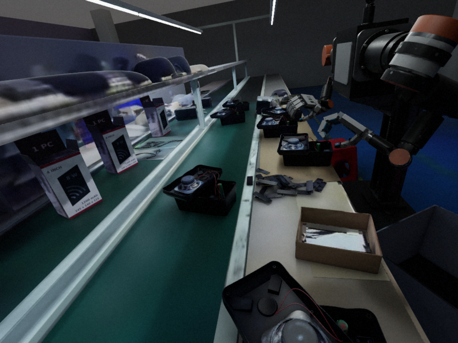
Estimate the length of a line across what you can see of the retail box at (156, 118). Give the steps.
Actual size ≈ 31.5 cm
Edges: (151, 101), (163, 136)
Size in the image = √((163 - 151)² + (136 - 101)²) = 37 px
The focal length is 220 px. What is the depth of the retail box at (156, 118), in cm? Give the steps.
Distance = focal length · actual size / size in the image = 220 · 31.5 / 37 = 187.3 cm
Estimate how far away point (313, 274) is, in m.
0.591
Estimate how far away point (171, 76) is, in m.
1.164
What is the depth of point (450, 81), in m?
0.673
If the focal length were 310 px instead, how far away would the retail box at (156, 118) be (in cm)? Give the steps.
Distance = focal length · actual size / size in the image = 310 · 31.5 / 37 = 263.9 cm
